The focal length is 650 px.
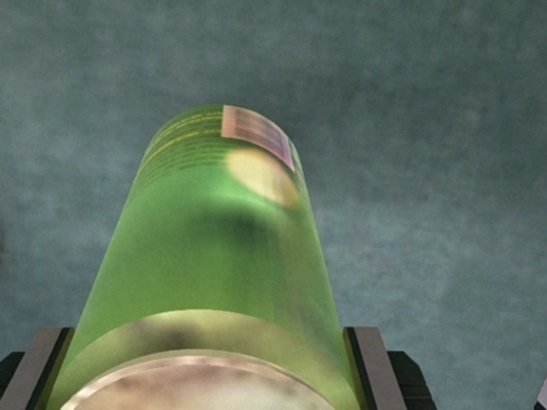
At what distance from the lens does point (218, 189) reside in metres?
0.154

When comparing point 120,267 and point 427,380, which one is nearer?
point 120,267

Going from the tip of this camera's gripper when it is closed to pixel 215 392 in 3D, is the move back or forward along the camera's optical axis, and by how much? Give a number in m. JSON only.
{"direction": "back", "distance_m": 0.036}

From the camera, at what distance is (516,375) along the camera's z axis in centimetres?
33.7

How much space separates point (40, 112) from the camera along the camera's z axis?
27.6cm

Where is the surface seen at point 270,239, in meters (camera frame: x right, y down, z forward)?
(-0.001, 0.007, 0.137)

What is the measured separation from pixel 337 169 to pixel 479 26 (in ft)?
0.270

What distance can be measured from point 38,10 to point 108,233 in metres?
0.101

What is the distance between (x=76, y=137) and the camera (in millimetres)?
281

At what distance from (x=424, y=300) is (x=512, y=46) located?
0.402 feet

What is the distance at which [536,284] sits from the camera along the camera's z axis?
0.317 meters

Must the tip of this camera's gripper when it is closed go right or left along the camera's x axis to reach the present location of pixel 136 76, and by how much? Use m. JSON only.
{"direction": "left", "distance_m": 0.044}

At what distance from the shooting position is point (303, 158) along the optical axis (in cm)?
28.9

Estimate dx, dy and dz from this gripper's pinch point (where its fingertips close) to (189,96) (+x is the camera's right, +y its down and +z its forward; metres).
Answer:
(-0.022, -0.081, 0.137)

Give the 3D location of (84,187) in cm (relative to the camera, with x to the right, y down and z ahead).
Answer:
(-8.5, -0.8, 29.0)

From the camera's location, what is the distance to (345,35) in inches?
10.60

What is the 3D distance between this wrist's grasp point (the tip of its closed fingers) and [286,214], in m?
0.040

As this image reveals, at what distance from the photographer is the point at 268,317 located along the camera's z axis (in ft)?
0.360

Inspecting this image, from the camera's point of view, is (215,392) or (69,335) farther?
(69,335)

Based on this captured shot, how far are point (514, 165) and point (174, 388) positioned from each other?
0.231 meters

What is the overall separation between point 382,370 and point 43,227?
21.6cm

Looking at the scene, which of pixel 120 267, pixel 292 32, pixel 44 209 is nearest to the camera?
pixel 120 267

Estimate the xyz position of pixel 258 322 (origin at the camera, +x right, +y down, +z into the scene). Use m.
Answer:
(-0.002, 0.019, 0.108)

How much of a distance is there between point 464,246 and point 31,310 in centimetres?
20.9

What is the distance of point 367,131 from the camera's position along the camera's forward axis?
0.285 meters

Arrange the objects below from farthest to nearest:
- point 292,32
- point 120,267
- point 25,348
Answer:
point 25,348, point 292,32, point 120,267

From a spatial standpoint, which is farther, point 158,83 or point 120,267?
point 158,83
